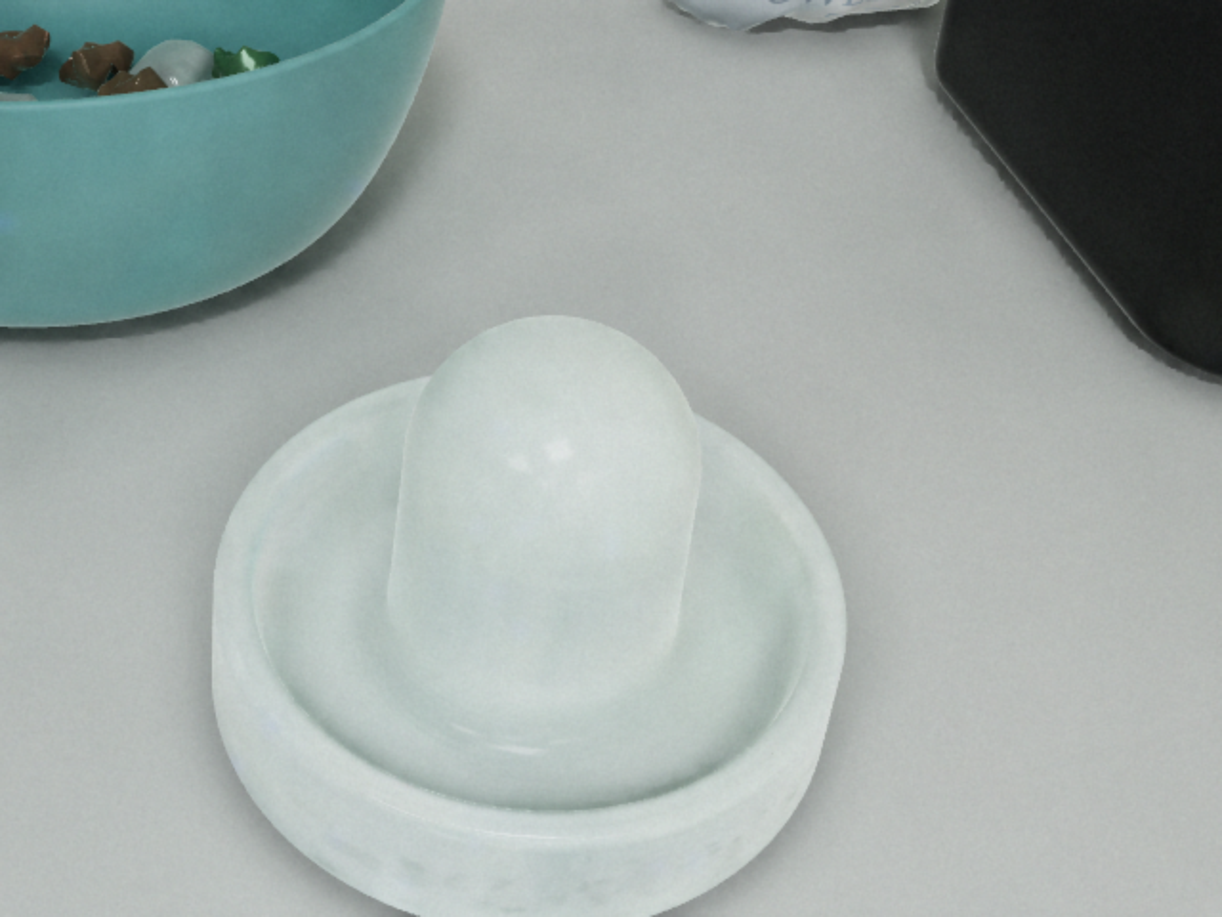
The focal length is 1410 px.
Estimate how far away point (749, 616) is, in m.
0.237
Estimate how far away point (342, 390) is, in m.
0.281
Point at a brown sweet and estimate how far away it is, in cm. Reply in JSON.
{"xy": [18, 52], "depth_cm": 33.0}
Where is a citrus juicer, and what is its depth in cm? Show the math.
Position in the image: (415, 648)
Endpoints: (304, 428), (742, 866)
Size in pixels = √((742 − 304)² + (866 − 428)²) = 619 px
Real size ≈ 10.0 cm
Distance from the camera = focal length × real size / size in pixels = 1410 × 10.0 / 619 = 22.8 cm
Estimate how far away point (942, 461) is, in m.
0.288
